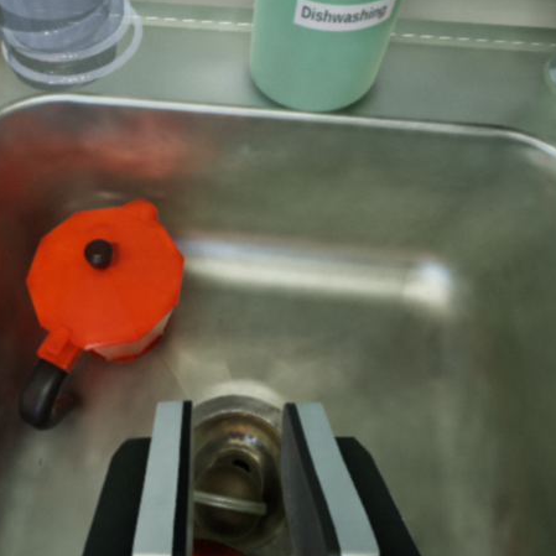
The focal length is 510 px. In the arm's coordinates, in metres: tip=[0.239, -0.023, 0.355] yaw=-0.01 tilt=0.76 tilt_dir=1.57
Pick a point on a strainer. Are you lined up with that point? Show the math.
Strainer: at (230, 504)
Where the gripper would land if it went straight down: (224, 510)
Error right in the picture ~ 0.004 m
Error up in the picture ~ 0.003 m
Picture right, in the arm's axes = (cos(yaw), sin(yaw)) = (cos(-0.01), sin(-0.01)) = (1.000, -0.010)
Picture up, in the arm's axes = (-sin(yaw), cos(yaw)) = (0.010, 1.000)
Move = error right * picture right + error up * picture up = 0.004 * (1.000, -0.010) + 0.003 * (0.010, 1.000) = (0.004, 0.003) m
New position = tip + move = (0.239, -0.023) + (0.004, 0.003) = (0.243, -0.020) m
Length of the move = sqrt(0.004**2 + 0.003**2) = 0.005 m
Lined up (within 0.02 m)? 0.005 < 0.02, so yes
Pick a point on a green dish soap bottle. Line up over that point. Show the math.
Green dish soap bottle: at (342, 9)
Where the gripper would land if it went straight down: (224, 510)
Error right in the picture ~ 0.055 m
Error up in the picture ~ 0.196 m
Picture right, in the arm's axes = (cos(yaw), sin(yaw)) = (cos(-0.01), sin(-0.01)) = (1.000, -0.010)
Picture up, in the arm's axes = (-sin(yaw), cos(yaw)) = (0.010, 1.000)
Move = error right * picture right + error up * picture up = 0.055 * (1.000, -0.010) + 0.196 * (0.010, 1.000) = (0.057, 0.195) m
New position = tip + move = (0.239, -0.023) + (0.057, 0.195) = (0.296, 0.172) m
Length of the move = sqrt(0.057**2 + 0.195**2) = 0.203 m
Lined up before the move (within 0.02 m)? 0.203 >= 0.02, so no
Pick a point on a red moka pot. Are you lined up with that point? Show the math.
Red moka pot: at (117, 310)
Where the gripper would land if it went straight down: (224, 510)
Error right in the picture ~ -0.068 m
Error up in the picture ~ 0.105 m
Picture right, in the arm's axes = (cos(yaw), sin(yaw)) = (cos(-0.01), sin(-0.01)) = (1.000, -0.010)
Picture up, in the arm's axes = (-sin(yaw), cos(yaw)) = (0.010, 1.000)
Move = error right * picture right + error up * picture up = -0.068 * (1.000, -0.010) + 0.105 * (0.010, 1.000) = (-0.067, 0.106) m
New position = tip + move = (0.239, -0.023) + (-0.067, 0.106) = (0.172, 0.083) m
Length of the move = sqrt((-0.067)**2 + 0.106**2) = 0.125 m
Lined up (within 0.02 m)? 0.125 >= 0.02, so no
